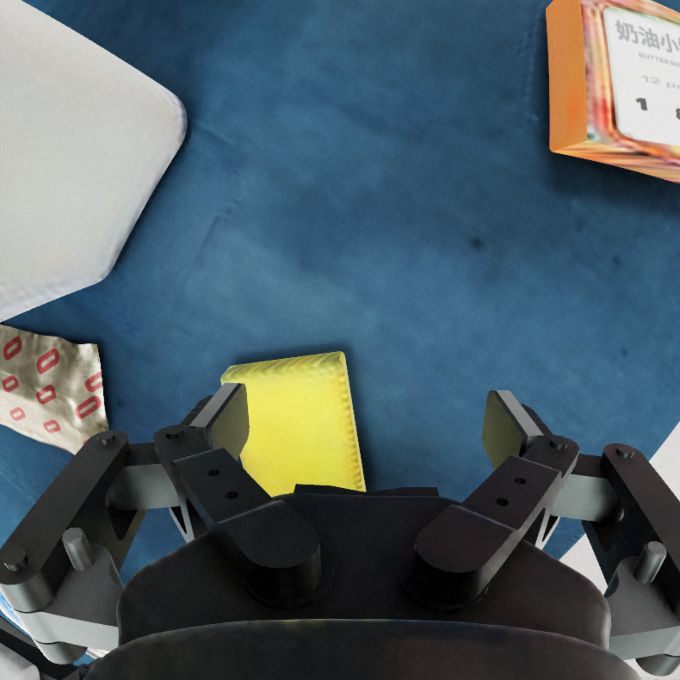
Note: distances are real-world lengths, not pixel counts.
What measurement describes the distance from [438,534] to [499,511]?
16 millimetres

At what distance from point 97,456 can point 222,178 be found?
0.177 metres

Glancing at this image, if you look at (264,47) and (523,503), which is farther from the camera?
(264,47)

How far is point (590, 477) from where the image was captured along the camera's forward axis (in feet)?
0.302

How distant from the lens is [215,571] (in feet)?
0.203

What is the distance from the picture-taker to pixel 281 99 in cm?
20.9

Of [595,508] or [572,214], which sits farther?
[572,214]

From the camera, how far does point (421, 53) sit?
19.6 cm

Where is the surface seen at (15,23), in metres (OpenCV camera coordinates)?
(-0.091, -0.087, 0.071)

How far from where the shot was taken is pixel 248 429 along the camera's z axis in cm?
15.2

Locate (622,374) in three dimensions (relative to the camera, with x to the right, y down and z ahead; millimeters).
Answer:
(184, 22, 237)

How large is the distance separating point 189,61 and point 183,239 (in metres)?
0.108

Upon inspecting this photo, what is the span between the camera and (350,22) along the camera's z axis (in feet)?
0.636

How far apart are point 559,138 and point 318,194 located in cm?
13.4

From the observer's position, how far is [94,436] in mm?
101

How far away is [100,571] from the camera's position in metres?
0.065

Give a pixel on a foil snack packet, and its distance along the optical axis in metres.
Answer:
(49, 401), 0.252 metres

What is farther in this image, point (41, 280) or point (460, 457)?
point (460, 457)
